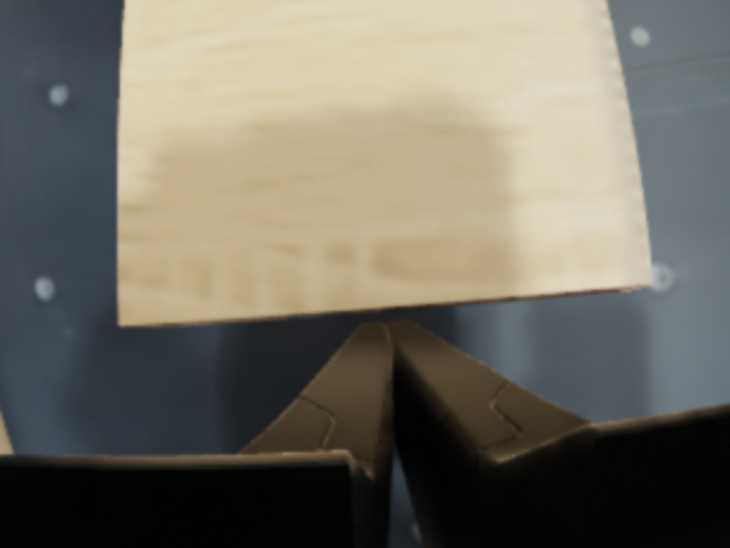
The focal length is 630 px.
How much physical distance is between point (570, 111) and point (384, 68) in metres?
0.03

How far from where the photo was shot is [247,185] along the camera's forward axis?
0.10 metres

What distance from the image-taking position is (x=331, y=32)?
4.07 inches

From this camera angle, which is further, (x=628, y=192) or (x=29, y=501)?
(x=628, y=192)

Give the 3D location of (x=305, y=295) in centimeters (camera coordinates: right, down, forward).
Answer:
(-1.0, 0.3, 10.0)

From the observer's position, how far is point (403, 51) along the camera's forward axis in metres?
0.10

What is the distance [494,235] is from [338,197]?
0.083 feet

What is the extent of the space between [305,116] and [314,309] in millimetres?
32

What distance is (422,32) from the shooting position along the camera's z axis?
100 mm

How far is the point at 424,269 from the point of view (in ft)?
0.32

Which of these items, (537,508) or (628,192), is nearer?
(537,508)

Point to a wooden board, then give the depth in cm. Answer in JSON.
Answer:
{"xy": [434, 17], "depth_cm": 10.0}

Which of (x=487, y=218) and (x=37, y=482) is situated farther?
(x=487, y=218)

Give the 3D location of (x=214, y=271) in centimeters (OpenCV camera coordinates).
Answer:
(-2.5, 0.0, 10.3)

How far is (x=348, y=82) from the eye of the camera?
10.2 cm

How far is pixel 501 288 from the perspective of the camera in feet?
0.31

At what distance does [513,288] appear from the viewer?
0.09 m

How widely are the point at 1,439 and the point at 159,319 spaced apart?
0.571 ft
